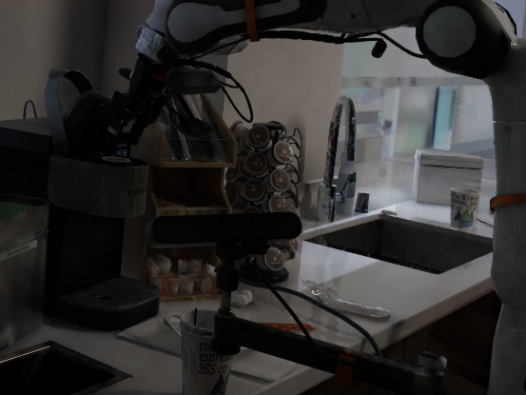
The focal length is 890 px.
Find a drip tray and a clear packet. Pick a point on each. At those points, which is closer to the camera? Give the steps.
Drip tray: at (121, 321), depth ≈ 155.3 cm
Clear packet: at (330, 294), depth ≈ 180.0 cm
Depths: 155.3 < 180.0
Closer to the camera: drip tray
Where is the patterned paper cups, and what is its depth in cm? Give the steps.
Pixel: (206, 370)
Edge pixels: (181, 367), (231, 364)
Span in the image = √((231 − 181)² + (367 − 364)²) = 50 px
True span ≈ 7.2 cm
Depth = focal length × true span / span in the image = 890 × 7.2 / 50 = 128.2 cm
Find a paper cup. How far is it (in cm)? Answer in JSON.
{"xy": [186, 318], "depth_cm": 130.9}
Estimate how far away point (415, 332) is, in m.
1.83
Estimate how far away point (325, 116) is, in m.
2.70
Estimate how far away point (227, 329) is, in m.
0.96
